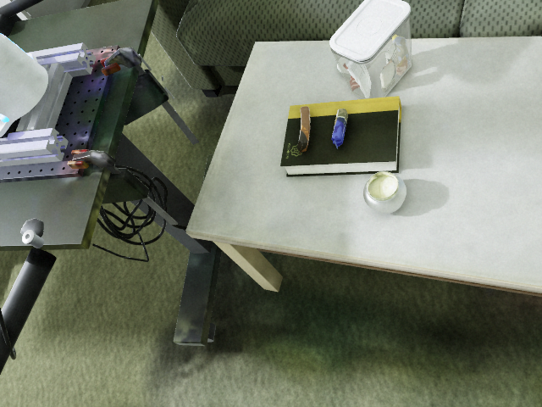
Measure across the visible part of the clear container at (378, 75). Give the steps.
Actual size ≈ 15.6 cm
Opposite edges: (343, 78), (411, 49)
Size in the image = √((411 − 343)² + (78 − 49)²) = 74 px
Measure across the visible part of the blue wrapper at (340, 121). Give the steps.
Actual size ≈ 8.3 cm
Opposite edges: (336, 145), (343, 108)
Size in the image = √((343 − 336)² + (145 − 108)²) = 38 px
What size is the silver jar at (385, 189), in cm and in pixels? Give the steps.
Actual size ≈ 7.9 cm
Opposite edges: (375, 211), (393, 173)
Size in the image = √((393 − 375)² + (211 − 173)²) = 42 px
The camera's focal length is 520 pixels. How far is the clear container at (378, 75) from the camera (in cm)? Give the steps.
Distance from the camera = focal length × actual size ÷ size in the image = 520 × 15.6 ÷ 74 = 109.6 cm
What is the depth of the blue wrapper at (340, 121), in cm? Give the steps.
Distance from the camera = focal length × actual size ÷ size in the image = 520 × 8.3 ÷ 38 = 113.6 cm
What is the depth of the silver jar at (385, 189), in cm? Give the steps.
Distance from the camera = focal length × actual size ÷ size in the image = 520 × 7.9 ÷ 42 = 97.8 cm
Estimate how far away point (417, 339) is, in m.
1.34
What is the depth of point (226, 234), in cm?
113.8
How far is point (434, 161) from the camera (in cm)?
105.4
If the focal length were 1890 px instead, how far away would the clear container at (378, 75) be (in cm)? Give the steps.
Distance from the camera = focal length × actual size ÷ size in the image = 1890 × 15.6 ÷ 74 = 398.4 cm
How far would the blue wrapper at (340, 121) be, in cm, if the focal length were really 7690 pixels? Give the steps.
Distance from the camera = focal length × actual size ÷ size in the image = 7690 × 8.3 ÷ 38 = 1679.7 cm
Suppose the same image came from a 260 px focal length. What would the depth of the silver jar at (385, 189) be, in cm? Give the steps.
Distance from the camera = focal length × actual size ÷ size in the image = 260 × 7.9 ÷ 42 = 48.9 cm
